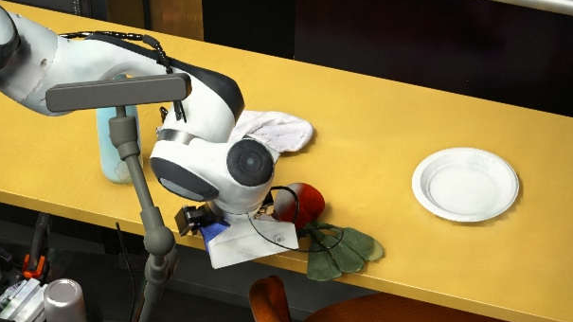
Query: Where along the depth axis is the surface at [7, 82], counting from the camera (feet)?
Result: around 8.2 feet
Query: Is the metal cup @ [61, 318] farther from the camera than the surface at [24, 209], or is it the other way around?
Result: the surface at [24, 209]
Query: From where this photo was taken, how far away is the surface at [302, 210] (feet)?
Result: around 9.4 feet
Query: When you look at this picture and think about how far things are from the camera, which would you say is nearer, the surface at [164, 235] or the white plate @ [444, 194]?
Result: the surface at [164, 235]
Query: How far away does the surface at [282, 171] sit from the point where this was shot (feet)?
Result: around 9.9 feet
